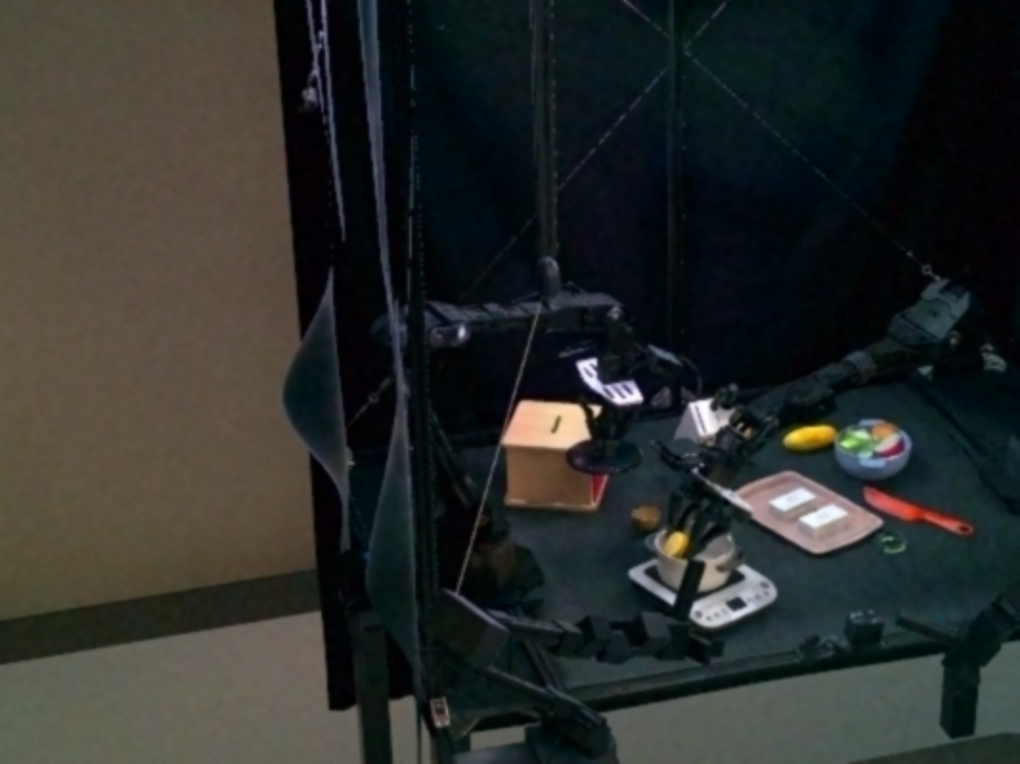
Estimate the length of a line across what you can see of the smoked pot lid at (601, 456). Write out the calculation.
Real size ≈ 11.3 cm
Edges: (566, 456), (643, 456)
Size in pixels = 643 − 566 = 77 px
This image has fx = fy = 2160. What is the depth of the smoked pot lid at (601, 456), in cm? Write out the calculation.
Distance = focal length × real size ÷ size in pixels = 2160 × 11.3 ÷ 77 = 317.0 cm
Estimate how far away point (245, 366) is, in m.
4.315
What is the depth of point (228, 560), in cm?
449.7
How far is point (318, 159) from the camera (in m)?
3.314
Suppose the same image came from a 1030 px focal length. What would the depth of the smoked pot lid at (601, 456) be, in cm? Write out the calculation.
Distance = focal length × real size ÷ size in pixels = 1030 × 11.3 ÷ 77 = 151.2 cm
